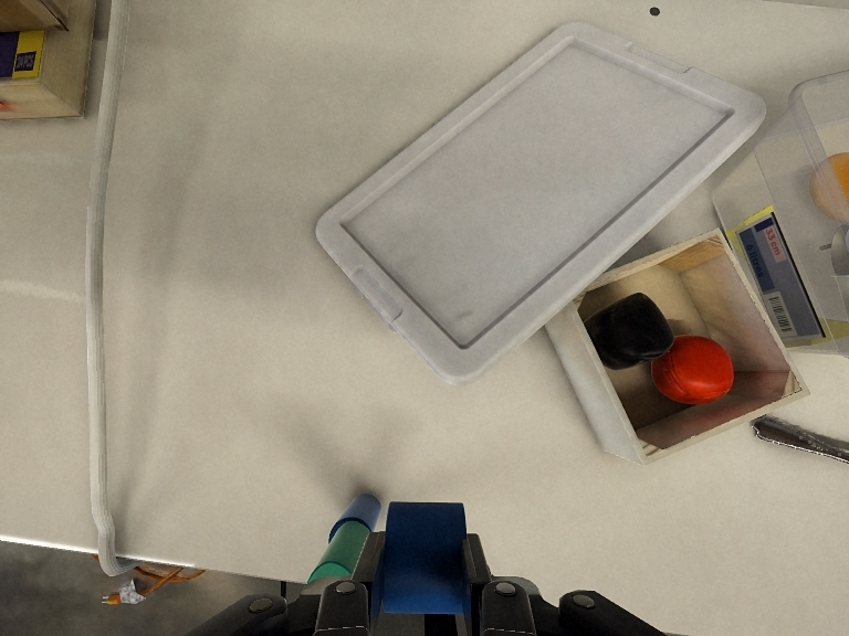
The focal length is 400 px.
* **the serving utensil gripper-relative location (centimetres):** right: 31.3, up: 0.9, forward: 17.7
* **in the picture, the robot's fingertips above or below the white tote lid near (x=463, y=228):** below
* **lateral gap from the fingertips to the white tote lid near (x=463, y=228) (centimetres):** right: 3.2
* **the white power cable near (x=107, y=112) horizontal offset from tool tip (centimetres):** left: 22.1
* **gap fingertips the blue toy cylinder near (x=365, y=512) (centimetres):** 15.4
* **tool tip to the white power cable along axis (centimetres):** 10.2
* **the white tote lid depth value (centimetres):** 32.3
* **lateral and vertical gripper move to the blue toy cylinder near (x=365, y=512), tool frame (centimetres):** left: 4.2, down: 3.2
